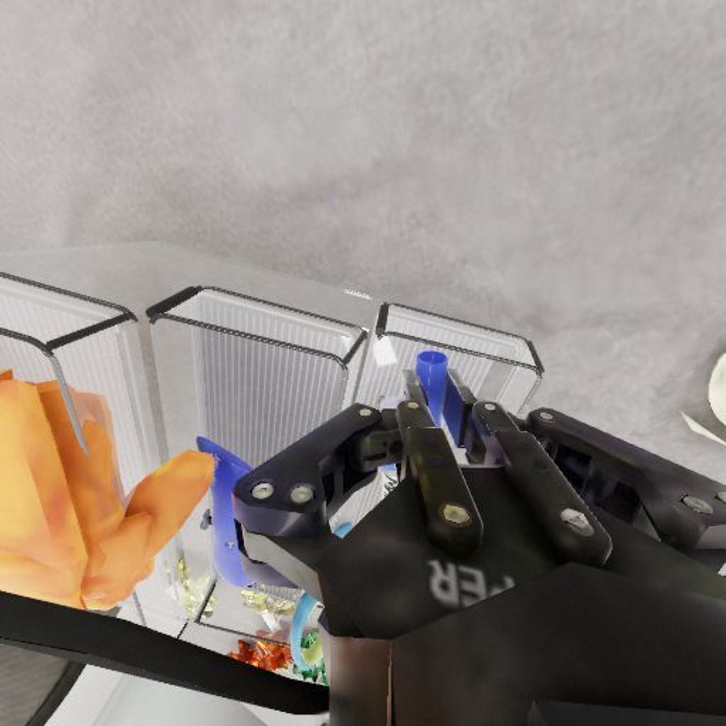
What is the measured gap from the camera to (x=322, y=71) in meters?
0.132

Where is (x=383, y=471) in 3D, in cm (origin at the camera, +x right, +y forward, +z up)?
(1.2, 20.1, -6.5)

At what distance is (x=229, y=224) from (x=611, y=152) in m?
0.166

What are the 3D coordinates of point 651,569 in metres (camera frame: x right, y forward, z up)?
(0.058, 0.068, -0.042)

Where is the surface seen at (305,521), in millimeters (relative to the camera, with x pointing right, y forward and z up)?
(-13, 78, -37)

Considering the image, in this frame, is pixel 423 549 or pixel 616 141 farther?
pixel 616 141

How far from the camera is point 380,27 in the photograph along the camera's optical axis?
0.400 feet

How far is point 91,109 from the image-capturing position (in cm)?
15.3

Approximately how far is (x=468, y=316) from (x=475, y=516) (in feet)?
0.378

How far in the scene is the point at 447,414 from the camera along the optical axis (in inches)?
6.24

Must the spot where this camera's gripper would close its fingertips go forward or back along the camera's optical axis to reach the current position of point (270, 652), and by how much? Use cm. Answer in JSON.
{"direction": "forward", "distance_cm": 19.0}

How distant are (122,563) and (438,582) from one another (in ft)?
0.488

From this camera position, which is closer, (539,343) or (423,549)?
(423,549)

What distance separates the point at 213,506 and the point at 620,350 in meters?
0.233

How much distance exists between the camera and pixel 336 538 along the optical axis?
80 mm

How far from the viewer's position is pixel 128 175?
166 millimetres

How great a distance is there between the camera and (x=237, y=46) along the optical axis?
0.437ft

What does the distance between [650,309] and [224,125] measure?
204 millimetres

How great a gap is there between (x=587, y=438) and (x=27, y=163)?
28.2cm

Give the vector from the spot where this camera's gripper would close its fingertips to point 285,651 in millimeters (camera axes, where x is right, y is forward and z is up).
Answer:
(-118, 194, -302)

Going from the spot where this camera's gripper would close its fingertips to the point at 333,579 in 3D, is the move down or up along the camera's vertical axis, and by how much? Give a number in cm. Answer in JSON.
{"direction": "down", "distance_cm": 3.0}

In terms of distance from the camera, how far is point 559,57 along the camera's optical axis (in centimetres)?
11.6

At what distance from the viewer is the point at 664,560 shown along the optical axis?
2.78 inches

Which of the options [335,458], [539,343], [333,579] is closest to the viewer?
[333,579]

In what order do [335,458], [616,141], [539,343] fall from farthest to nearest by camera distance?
[539,343] > [616,141] > [335,458]

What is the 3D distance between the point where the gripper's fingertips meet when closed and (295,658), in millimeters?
203

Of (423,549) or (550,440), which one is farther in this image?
(550,440)
